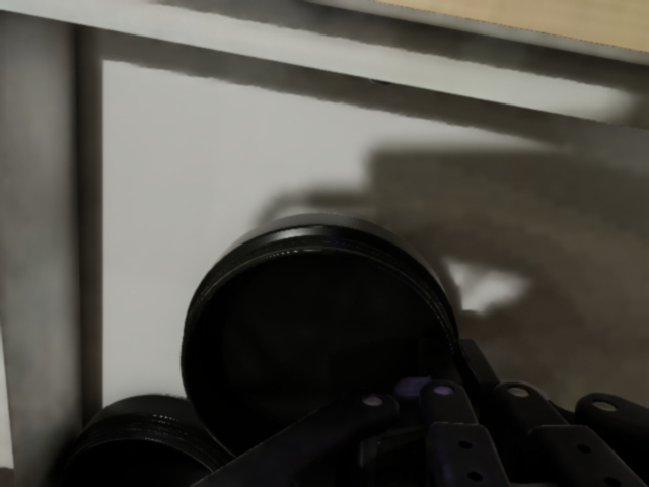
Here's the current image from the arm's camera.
The depth at the spot at pixel [46, 346] is 21 cm.
From the viewpoint of this photo, the spot at pixel [25, 230] is 18 cm away.
The depth of the spot at pixel [327, 175] is 20 cm.
The estimated distance from the spot at pixel [244, 69] to the spot at pixel [327, 175] is 5 cm.
